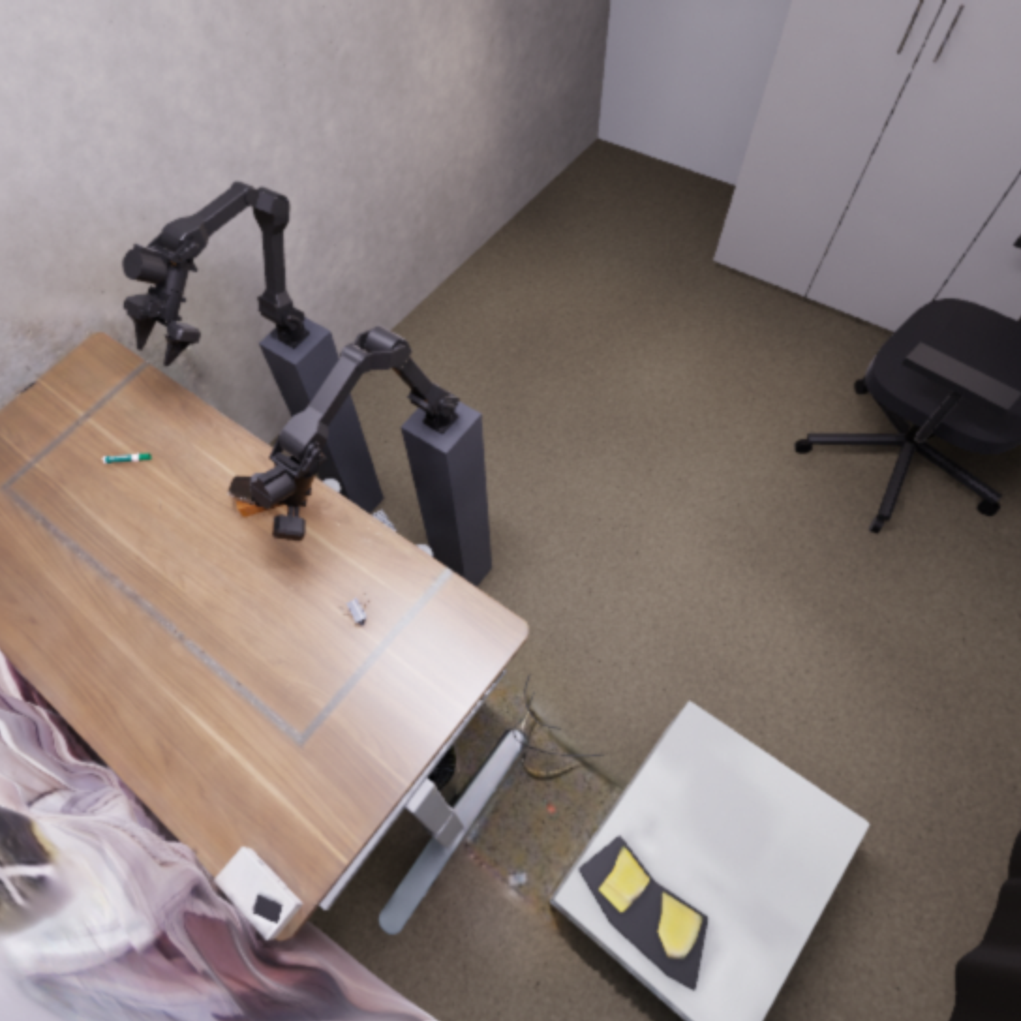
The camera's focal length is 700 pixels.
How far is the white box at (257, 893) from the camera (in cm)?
120.0
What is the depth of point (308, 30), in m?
1.973
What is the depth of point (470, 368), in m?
2.876
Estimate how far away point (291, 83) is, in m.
2.022
